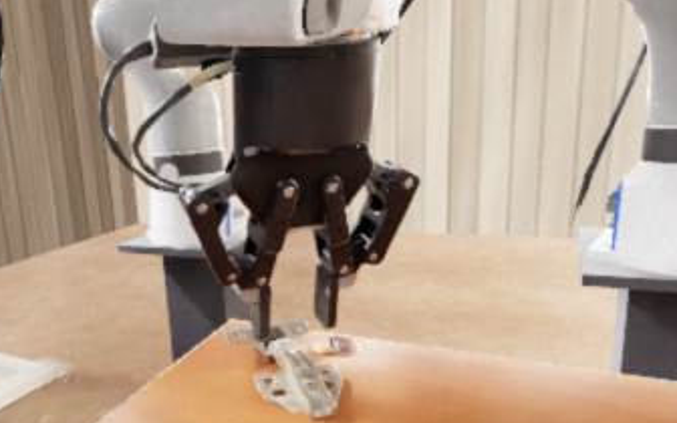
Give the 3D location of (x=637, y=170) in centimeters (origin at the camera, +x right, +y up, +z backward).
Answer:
(28.2, 3.6, -68.2)

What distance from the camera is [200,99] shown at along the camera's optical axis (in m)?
0.80

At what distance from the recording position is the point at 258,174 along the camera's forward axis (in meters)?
0.30

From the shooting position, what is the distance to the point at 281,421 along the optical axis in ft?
1.06

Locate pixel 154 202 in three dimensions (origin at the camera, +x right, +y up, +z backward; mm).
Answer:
(-294, 14, -837)

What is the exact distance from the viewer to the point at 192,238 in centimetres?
80.6

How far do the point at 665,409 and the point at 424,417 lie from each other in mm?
127

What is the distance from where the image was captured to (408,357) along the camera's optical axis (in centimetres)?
41.4

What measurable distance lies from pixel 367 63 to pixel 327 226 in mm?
92

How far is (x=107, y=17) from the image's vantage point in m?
0.76

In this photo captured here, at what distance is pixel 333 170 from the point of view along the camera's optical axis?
12.69 inches

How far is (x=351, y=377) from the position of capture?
14.98 inches
